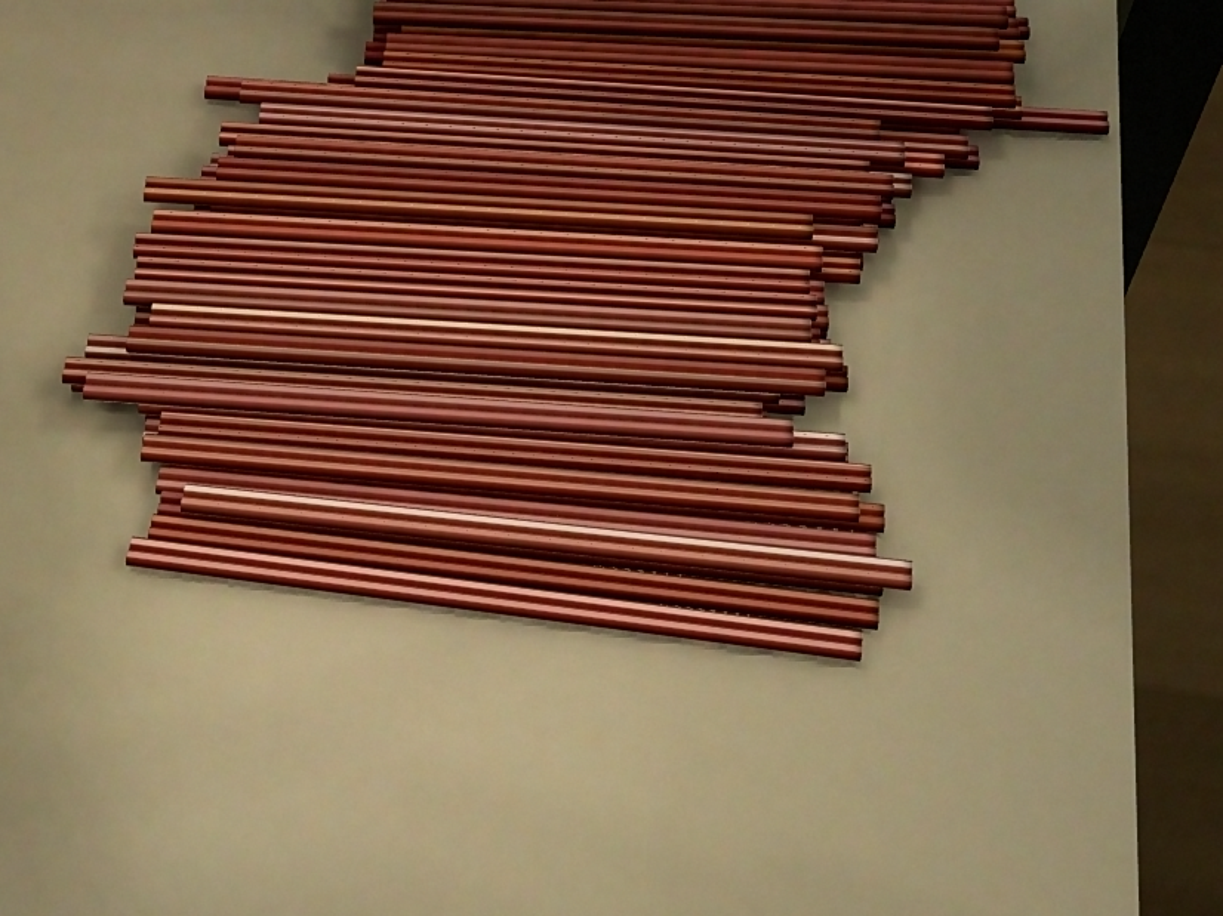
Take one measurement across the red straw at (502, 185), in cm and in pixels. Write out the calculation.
Actual span ≈ 13.0 cm
Endpoints: (216, 169), (880, 208)
Apparent span = √((880 − 216)² + (208 − 169)²) = 665 px
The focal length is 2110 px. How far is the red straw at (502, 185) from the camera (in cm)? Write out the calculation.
Depth = focal length × actual span / apparent span = 2110 × 13.0 / 665 = 41.2 cm
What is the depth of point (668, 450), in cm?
38.4
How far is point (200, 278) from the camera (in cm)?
40.1
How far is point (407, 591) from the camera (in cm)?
37.0
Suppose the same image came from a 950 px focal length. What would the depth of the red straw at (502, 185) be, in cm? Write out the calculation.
Depth = focal length × actual span / apparent span = 950 × 13.0 / 665 = 18.6 cm
